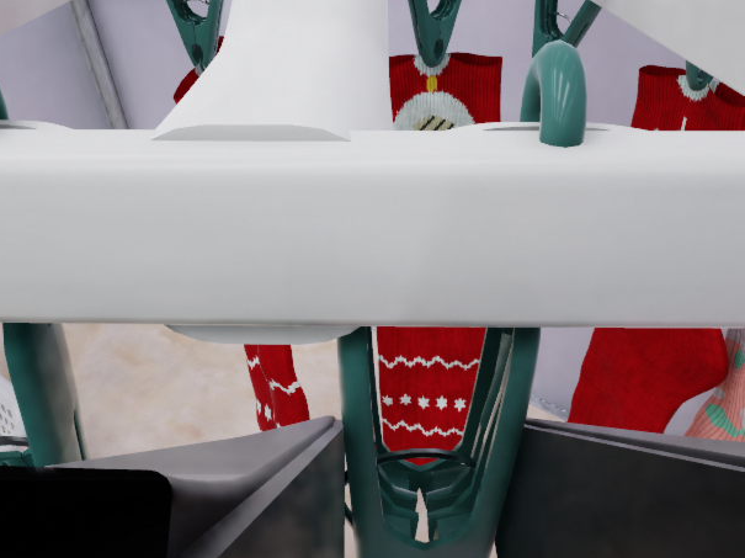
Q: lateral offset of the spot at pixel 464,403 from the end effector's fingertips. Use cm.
right 7.1 centimeters
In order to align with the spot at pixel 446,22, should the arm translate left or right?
right
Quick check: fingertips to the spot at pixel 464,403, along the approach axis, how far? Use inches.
around 12.4 inches
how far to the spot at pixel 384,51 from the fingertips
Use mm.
around 54 millimeters
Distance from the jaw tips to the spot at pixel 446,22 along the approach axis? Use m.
around 0.314 meters
